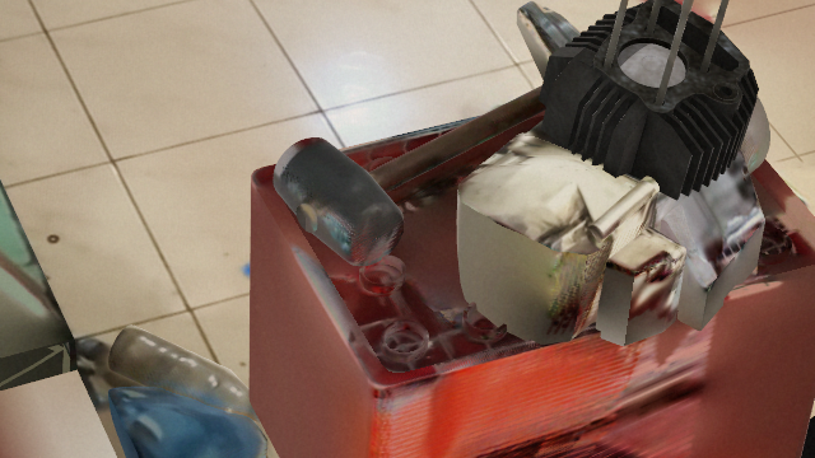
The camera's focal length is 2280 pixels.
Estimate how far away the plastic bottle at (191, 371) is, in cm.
285.0
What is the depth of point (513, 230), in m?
1.654
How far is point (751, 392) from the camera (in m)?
1.860
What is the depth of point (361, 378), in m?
1.707
